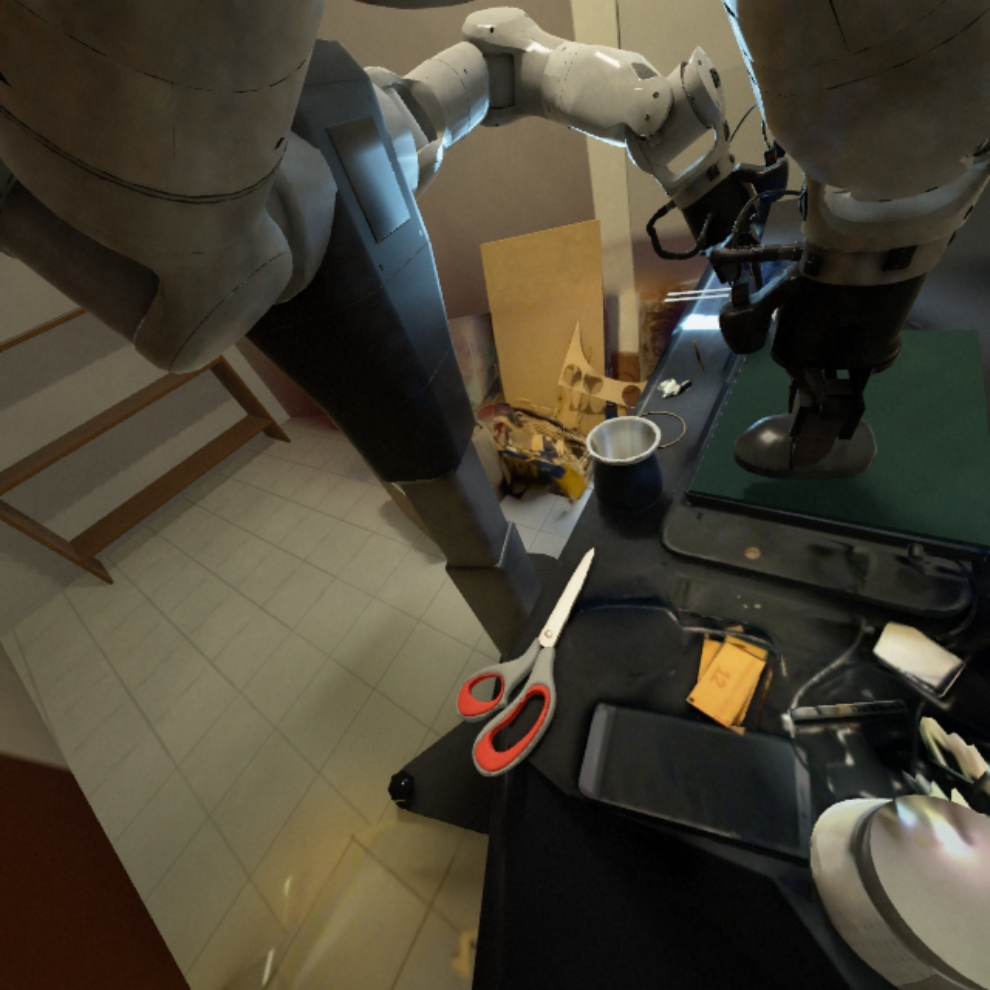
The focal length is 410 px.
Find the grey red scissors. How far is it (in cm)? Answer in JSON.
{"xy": [548, 634], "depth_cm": 42.3}
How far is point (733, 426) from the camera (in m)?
0.518
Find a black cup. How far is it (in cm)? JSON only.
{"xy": [638, 463], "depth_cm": 45.2}
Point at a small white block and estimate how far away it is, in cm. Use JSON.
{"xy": [904, 641], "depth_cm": 33.2}
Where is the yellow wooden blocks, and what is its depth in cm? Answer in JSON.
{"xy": [735, 670], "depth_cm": 35.1}
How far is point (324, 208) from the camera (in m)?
0.311
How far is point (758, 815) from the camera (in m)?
0.285
